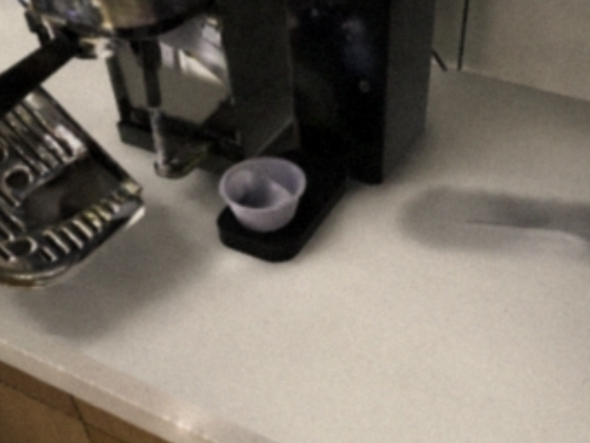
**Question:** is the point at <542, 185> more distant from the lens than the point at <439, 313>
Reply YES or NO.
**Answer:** YES

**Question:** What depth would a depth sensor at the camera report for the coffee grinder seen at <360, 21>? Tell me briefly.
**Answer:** Depth: 633 mm.

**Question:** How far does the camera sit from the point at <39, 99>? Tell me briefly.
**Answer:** About 654 mm from the camera.

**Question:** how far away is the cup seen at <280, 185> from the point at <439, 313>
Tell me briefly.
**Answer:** approx 216 mm

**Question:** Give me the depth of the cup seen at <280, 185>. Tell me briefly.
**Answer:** About 718 mm.

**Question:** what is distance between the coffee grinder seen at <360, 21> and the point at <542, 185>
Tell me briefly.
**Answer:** About 295 mm.

